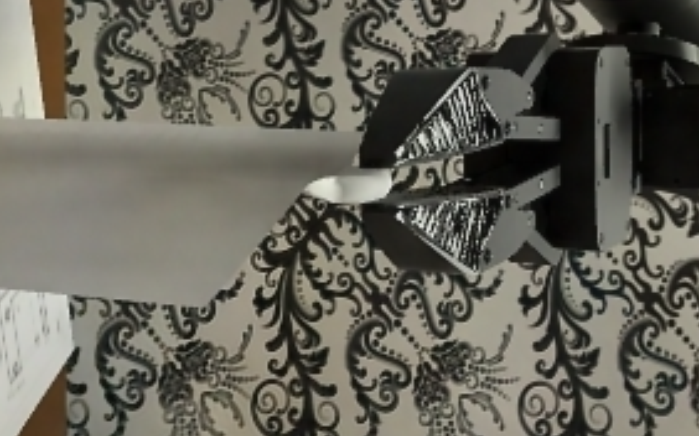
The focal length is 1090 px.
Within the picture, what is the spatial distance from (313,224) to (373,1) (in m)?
0.181

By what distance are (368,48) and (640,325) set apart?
294 millimetres

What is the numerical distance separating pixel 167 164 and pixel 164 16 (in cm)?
57.6

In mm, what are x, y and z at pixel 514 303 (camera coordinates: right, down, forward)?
(124, 64, 835)

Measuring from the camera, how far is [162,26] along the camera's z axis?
858mm

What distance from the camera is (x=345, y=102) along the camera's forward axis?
0.847 meters

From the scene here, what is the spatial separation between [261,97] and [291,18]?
2.64 inches

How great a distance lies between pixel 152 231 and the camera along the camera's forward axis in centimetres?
22.5

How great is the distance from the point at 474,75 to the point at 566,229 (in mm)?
101

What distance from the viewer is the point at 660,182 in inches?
18.32

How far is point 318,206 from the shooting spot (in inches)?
33.37

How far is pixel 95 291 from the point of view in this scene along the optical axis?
0.607 feet

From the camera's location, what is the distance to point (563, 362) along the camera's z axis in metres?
0.832

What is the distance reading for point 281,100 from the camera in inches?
33.49

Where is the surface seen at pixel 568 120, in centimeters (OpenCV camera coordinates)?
(8.3, -3.7, 41.5)

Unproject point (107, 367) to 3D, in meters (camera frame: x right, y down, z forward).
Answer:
(-0.192, 0.119, 0.859)

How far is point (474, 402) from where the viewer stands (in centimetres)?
83.7
